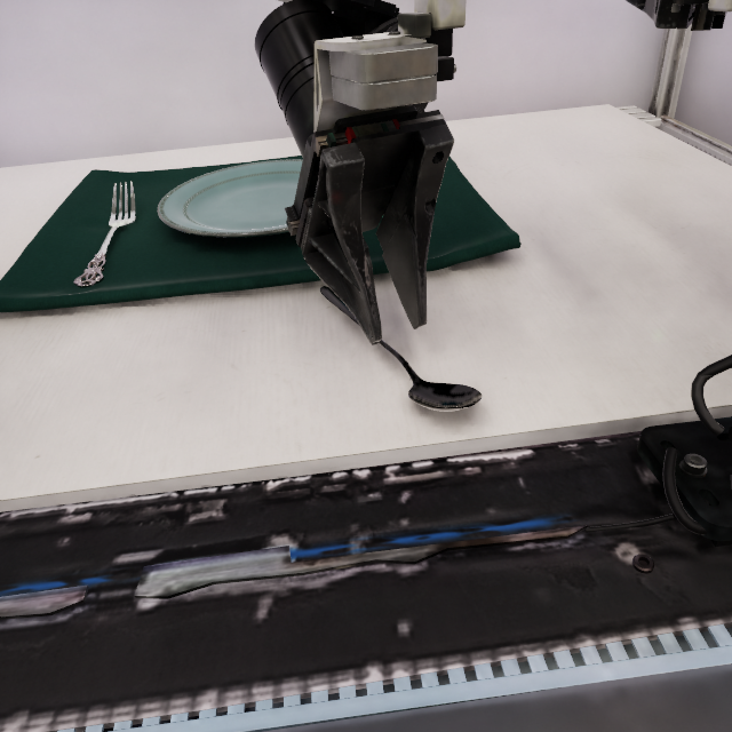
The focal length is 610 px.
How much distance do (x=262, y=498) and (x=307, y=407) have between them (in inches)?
3.11

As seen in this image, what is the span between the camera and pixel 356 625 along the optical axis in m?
0.261

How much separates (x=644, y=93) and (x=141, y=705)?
3.503 ft

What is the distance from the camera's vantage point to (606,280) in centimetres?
49.4

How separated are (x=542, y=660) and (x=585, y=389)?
0.186m

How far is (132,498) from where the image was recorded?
33.2 cm

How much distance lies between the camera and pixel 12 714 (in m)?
0.241

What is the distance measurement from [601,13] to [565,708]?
0.971m

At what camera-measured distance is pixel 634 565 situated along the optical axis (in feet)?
0.898

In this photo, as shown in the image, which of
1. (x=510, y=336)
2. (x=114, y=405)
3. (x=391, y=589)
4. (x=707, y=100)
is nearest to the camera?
(x=391, y=589)

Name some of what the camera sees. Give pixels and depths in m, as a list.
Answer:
- light teal plate (247, 203): 0.665 m
- black spoon (423, 391): 0.389 m
- silver fork (89, 271): 0.560 m

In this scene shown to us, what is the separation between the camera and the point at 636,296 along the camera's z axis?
47.0cm

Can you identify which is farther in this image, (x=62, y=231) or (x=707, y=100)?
(x=707, y=100)

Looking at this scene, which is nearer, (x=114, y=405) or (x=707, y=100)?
(x=114, y=405)

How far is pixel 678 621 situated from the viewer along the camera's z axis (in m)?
0.252

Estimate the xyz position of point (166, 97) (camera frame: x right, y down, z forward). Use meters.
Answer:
(-0.297, -0.399, 0.904)

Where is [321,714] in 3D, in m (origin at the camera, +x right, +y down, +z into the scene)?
(-0.017, 0.133, 0.233)

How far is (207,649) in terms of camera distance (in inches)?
10.13
